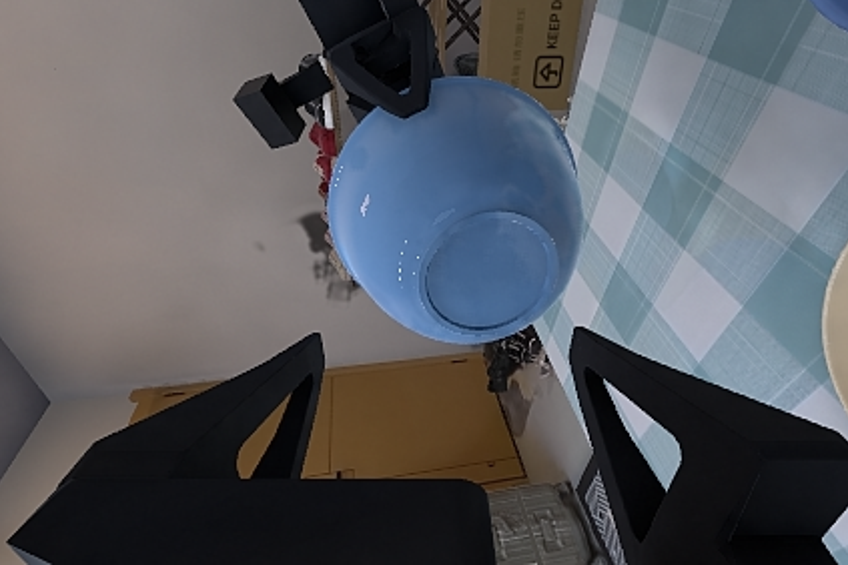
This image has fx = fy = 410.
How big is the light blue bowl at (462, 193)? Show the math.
Actual size ≈ 14.4 cm
Edge pixels: (346, 268), (574, 158)
Size in the image = √((574 - 346)² + (268 - 158)²) = 253 px
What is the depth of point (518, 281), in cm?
20.9
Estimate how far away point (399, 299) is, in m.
0.212
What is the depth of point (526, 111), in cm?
23.0
